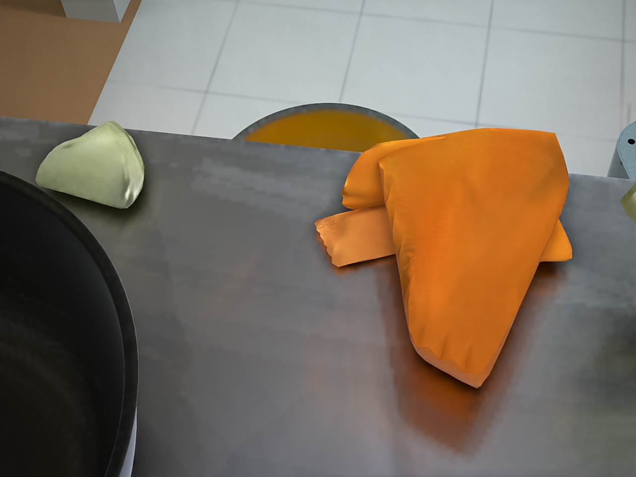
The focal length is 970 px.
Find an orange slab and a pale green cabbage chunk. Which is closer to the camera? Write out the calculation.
Orange slab: at (499, 209), depth ≈ 36.8 cm
Pale green cabbage chunk: at (117, 162), depth ≈ 41.6 cm
Compare the depths: 36.8 < 41.6
Answer: orange slab
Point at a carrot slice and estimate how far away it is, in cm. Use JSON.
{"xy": [345, 236], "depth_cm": 39.5}
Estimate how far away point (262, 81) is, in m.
2.263
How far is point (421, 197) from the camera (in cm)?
37.3
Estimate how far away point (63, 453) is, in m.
0.353
